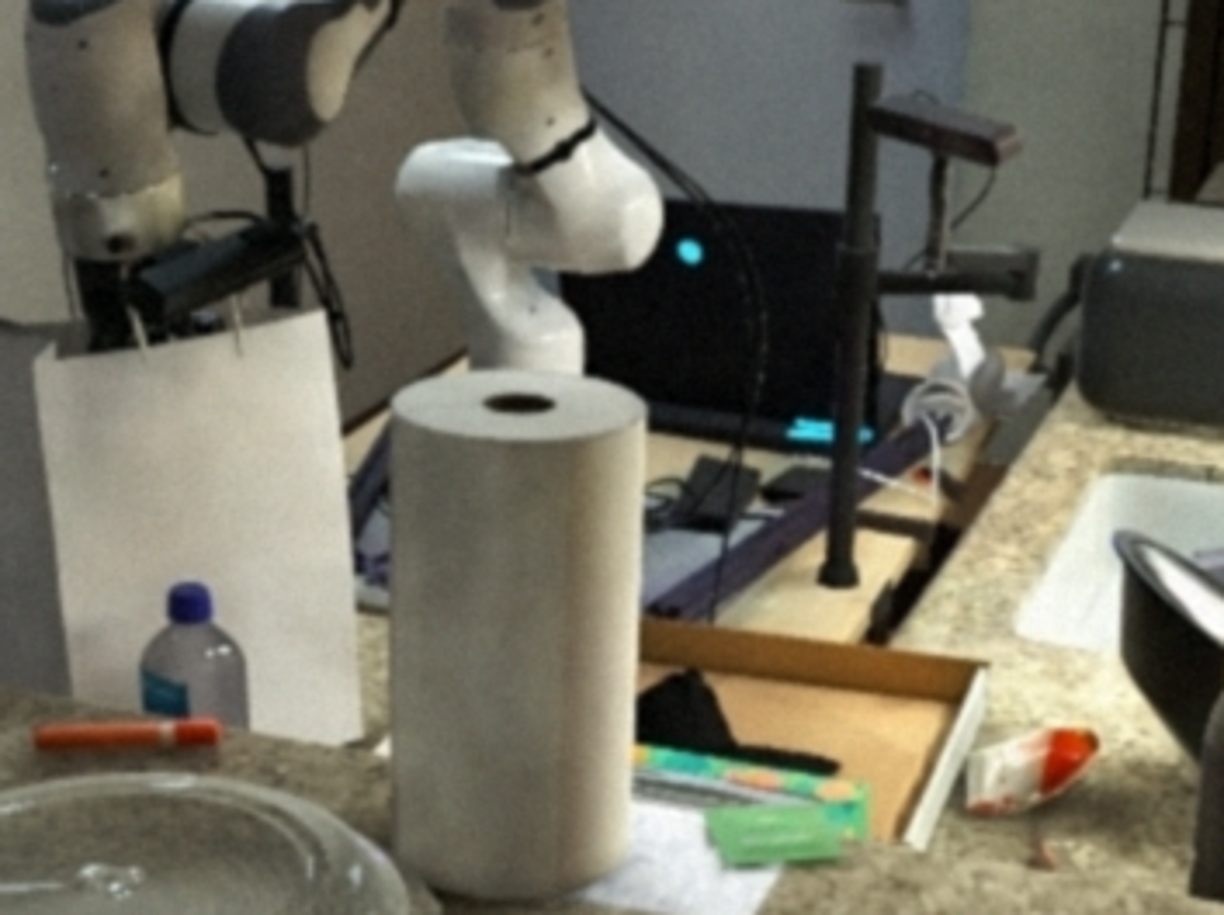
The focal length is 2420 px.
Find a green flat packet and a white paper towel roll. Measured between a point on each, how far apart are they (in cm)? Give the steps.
Green flat packet: at (733, 843), depth ≈ 148.5 cm
White paper towel roll: at (473, 802), depth ≈ 138.8 cm
Offset across the image ≈ 15.3 cm
Depth offset = 148.5 - 138.8 = 9.7 cm
Total distance = sqrt(offset across the image^2 + depth offset^2) = sqrt(15.3^2 + 9.7^2) = 18.1 cm
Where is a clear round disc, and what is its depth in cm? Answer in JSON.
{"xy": [102, 899], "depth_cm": 133.7}
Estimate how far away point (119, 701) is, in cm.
172.9
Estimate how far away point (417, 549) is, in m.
1.348
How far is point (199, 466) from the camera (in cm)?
171.4
